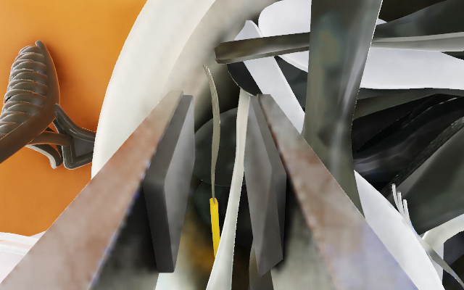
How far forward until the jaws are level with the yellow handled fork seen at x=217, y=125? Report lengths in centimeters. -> 3.1
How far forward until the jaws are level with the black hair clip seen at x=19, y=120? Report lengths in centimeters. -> 4.7
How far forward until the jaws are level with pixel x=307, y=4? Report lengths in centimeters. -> 7.1
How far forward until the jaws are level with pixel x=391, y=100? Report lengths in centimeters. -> 4.5
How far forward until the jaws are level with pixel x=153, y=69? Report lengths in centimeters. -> 1.1
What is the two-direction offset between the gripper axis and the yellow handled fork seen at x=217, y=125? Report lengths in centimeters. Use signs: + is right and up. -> -0.2, -1.3
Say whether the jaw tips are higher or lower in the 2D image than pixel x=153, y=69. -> Lower.
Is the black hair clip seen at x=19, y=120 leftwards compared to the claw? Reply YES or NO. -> YES.
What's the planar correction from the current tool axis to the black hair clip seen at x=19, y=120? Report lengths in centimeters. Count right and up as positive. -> -10.3, -1.6
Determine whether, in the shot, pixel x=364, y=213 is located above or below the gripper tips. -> Below.
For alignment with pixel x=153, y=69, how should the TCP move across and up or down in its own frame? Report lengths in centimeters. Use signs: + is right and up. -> -2.1, 1.7
